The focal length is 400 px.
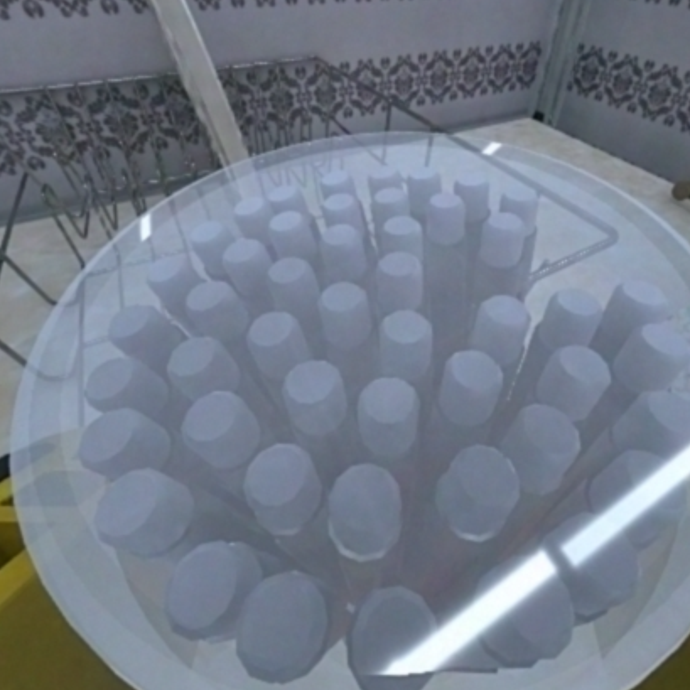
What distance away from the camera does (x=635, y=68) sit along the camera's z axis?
1.474 feet

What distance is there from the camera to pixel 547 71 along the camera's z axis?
0.540m

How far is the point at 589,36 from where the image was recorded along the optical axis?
48.4cm

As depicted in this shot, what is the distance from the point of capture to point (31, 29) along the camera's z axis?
37.1 centimetres

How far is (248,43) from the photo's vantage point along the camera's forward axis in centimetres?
42.2

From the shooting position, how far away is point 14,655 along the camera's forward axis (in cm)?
5.1

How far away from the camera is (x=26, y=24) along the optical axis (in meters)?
0.367

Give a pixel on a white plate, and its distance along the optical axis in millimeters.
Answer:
[213, 93], 242 millimeters
